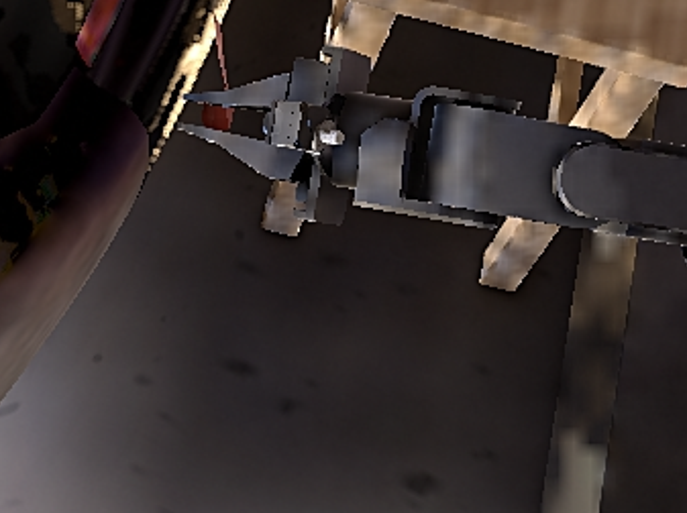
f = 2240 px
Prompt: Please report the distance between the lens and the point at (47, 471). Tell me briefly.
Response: 7 feet, roughly.

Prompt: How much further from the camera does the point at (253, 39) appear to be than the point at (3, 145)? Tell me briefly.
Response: The gap is 3 feet.

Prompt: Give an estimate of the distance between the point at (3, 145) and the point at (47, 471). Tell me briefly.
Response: My estimate is 2 feet.

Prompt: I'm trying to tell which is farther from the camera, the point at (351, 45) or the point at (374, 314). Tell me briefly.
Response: The point at (374, 314), by depth.

